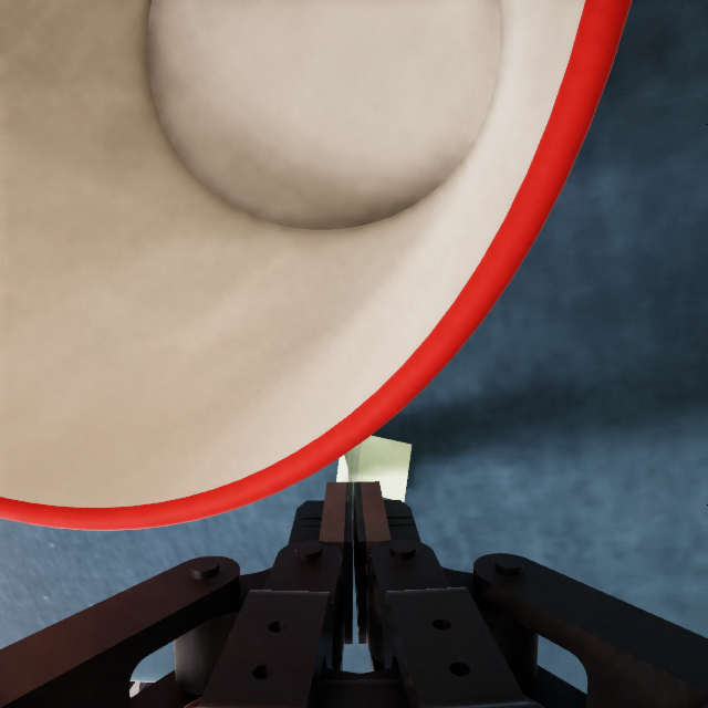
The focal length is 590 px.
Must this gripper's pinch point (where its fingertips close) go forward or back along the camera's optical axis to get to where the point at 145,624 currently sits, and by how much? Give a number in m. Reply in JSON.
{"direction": "back", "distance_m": 0.060}

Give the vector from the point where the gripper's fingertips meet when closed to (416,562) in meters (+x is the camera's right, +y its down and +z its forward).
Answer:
(0.011, -0.006, -0.042)

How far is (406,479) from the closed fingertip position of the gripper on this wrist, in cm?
3.5

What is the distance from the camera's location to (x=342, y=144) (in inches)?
5.61

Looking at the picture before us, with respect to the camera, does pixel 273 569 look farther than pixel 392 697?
Yes

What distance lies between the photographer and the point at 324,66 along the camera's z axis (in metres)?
0.137

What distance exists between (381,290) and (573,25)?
0.047m

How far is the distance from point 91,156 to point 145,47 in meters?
0.037

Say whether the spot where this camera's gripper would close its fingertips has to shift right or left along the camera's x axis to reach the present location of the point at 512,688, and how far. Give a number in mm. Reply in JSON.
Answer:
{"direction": "right", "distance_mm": 18}

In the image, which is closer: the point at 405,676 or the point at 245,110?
the point at 405,676

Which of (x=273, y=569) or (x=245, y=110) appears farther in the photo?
(x=245, y=110)

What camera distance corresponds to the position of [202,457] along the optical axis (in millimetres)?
65

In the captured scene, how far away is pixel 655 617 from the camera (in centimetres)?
9.0

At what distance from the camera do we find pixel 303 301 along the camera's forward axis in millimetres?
105

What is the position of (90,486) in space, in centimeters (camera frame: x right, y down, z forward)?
(-3.0, 1.5, 6.7)

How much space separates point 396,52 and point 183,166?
0.061m

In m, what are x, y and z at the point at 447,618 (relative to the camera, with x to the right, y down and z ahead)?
(0.013, 0.036, 0.081)

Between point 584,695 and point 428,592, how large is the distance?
38 millimetres

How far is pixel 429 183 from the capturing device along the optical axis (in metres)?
0.140

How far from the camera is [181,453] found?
0.224ft

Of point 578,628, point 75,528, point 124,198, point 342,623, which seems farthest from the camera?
point 124,198

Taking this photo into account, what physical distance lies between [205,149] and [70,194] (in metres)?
0.042

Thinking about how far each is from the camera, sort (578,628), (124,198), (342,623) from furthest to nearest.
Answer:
(124,198), (342,623), (578,628)

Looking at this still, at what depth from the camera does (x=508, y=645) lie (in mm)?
100

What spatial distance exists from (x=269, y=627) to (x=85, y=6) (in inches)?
5.09

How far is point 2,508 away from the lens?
0.216 ft

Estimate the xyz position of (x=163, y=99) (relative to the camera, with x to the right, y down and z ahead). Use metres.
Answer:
(-0.049, -0.065, 0.151)
